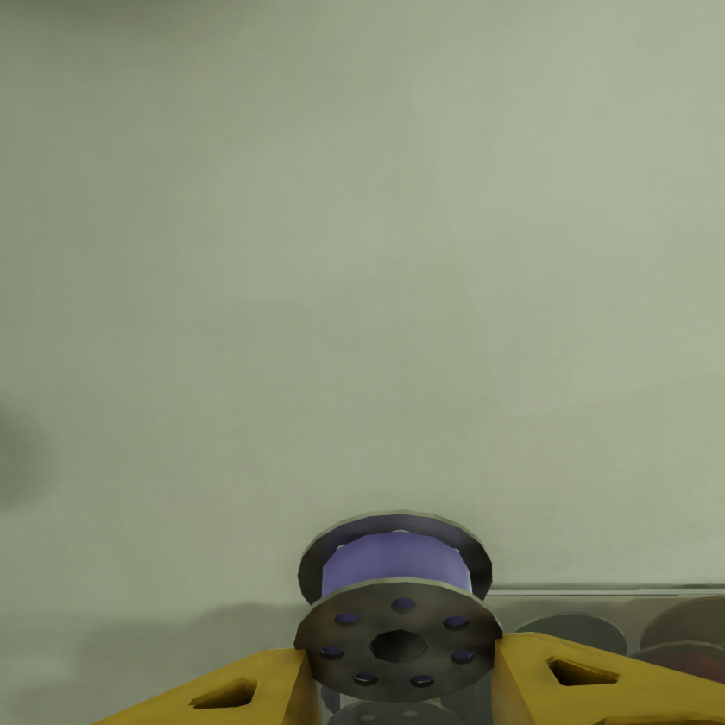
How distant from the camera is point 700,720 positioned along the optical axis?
2.78 inches

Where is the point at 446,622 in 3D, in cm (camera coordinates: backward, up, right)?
(-8.8, -2.6, 0.8)

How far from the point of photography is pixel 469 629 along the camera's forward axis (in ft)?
0.287

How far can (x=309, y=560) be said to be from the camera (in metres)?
0.094

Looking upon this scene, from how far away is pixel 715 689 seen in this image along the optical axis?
75 millimetres

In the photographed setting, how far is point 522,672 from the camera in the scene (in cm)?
8.0

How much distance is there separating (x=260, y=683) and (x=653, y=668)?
3.5 cm

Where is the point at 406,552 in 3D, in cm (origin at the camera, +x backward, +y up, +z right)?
(-8.9, -1.9, 0.4)

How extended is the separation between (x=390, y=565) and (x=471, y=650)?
0.012 metres

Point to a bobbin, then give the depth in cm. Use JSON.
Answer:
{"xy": [426, 622], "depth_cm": 8.7}

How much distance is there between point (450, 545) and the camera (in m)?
0.092

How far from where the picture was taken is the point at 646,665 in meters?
0.080

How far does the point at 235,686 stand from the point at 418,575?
20mm

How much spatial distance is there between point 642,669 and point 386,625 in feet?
0.078

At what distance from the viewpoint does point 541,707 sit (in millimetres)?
74
